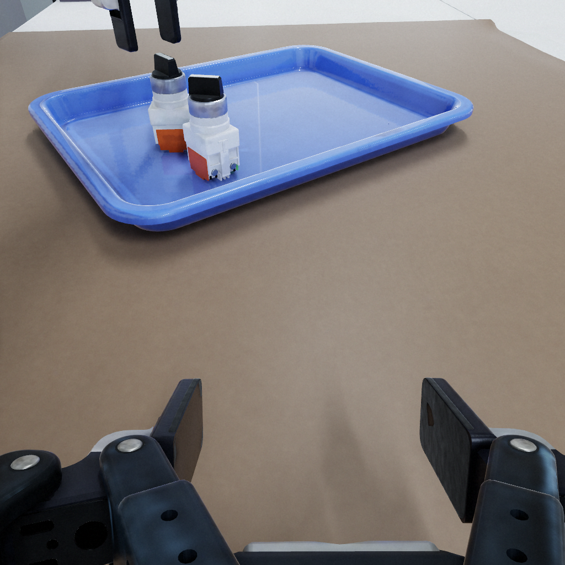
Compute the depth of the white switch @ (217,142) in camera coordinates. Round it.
33 centimeters
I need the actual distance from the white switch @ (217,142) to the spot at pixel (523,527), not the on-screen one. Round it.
31 centimeters
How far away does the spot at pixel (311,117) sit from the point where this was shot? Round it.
45 centimeters
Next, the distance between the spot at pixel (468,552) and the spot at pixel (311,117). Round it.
44 centimeters
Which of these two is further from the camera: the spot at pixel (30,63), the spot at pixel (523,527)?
the spot at pixel (30,63)
